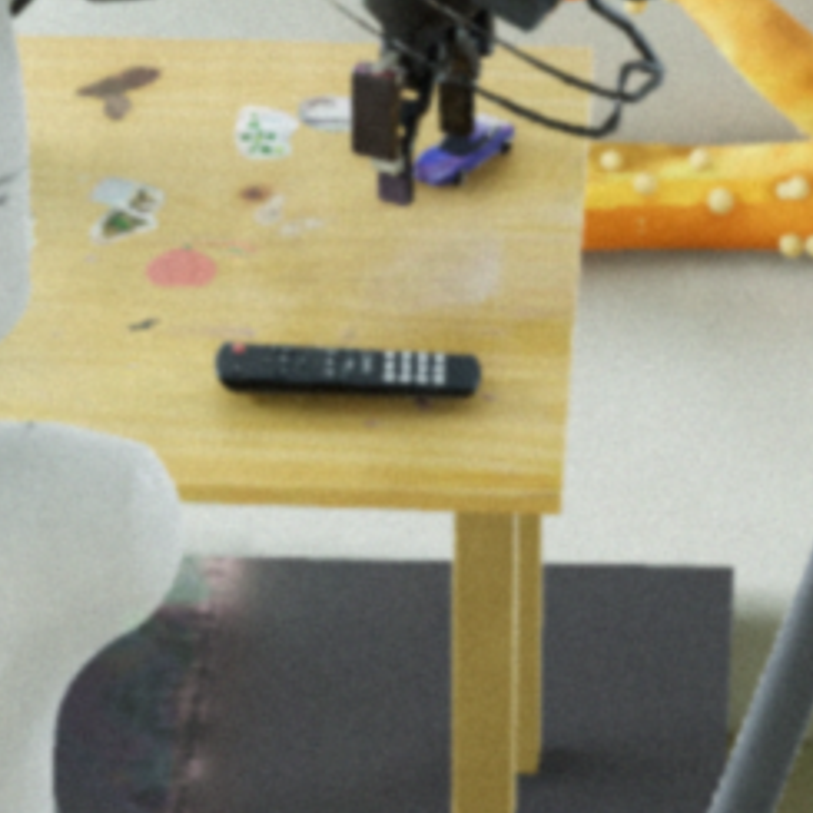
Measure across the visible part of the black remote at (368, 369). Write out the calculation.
True size ≈ 15.3 cm
Opposite edges: (216, 367), (480, 372)
Size in the image = √((480 - 216)² + (372 - 367)²) = 264 px
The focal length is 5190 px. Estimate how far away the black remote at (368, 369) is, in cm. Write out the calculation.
Distance from the camera = focal length × true size / size in the image = 5190 × 15.3 / 264 = 300.8 cm
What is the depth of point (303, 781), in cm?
354.6
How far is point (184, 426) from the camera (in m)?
2.979
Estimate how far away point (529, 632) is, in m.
3.482
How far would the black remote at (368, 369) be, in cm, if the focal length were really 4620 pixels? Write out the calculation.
Distance from the camera = focal length × true size / size in the image = 4620 × 15.3 / 264 = 267.8 cm
